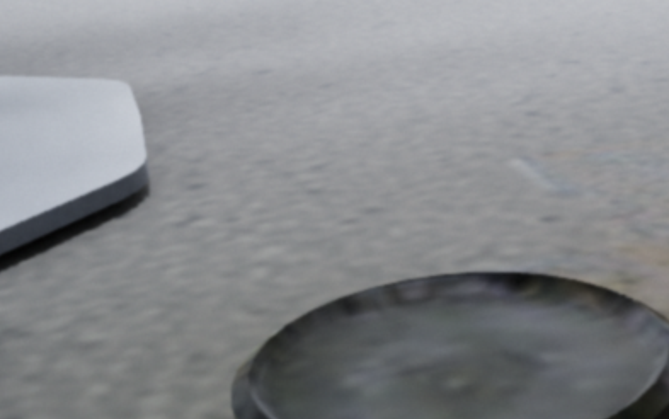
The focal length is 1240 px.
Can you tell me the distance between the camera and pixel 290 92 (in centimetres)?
97.0

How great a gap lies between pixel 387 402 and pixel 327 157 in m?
0.482

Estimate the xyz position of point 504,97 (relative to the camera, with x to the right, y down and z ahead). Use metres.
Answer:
(0.121, -0.079, 0.877)

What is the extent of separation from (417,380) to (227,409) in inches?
6.53

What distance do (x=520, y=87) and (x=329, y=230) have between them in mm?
304

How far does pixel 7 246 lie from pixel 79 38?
0.710m

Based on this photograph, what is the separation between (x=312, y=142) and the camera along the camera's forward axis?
82.3 cm

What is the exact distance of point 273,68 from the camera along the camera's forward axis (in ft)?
3.494

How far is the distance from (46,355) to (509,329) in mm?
265

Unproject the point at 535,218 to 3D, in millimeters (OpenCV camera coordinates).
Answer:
(103, 5, 629)

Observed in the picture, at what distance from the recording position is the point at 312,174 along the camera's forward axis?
752 mm

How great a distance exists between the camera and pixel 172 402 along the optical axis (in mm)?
481

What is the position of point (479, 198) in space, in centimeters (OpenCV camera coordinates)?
(7.9, -0.6, 67.1)

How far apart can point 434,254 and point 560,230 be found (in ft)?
0.215

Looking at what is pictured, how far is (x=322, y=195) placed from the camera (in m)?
0.710

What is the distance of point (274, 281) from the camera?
1.934ft

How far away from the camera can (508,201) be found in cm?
66.0

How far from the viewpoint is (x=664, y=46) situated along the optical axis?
97.6cm
